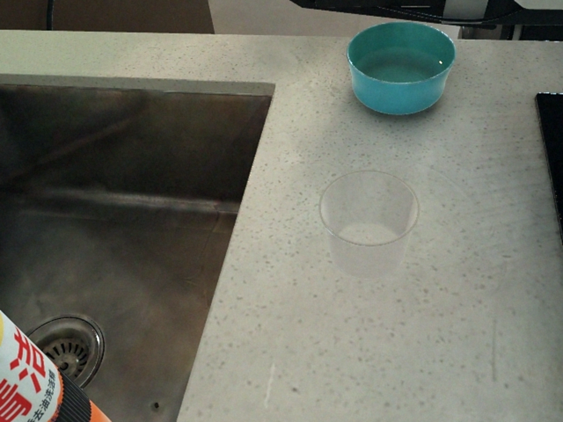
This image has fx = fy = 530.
The clear cup @ (362, 219) or the blue bowl @ (399, 57): which one is farther away from the camera? Use a full sentence. -> Between the clear cup @ (362, 219) and the blue bowl @ (399, 57), the one lying at greater depth is the blue bowl.
Judge whether pixel (147, 128) lies more than 50 cm away from the camera. -> yes
Let me know the depth of pixel (319, 78). Use a full sentence. -> The z-distance from the camera to pixel (319, 78) is 62.1 cm.
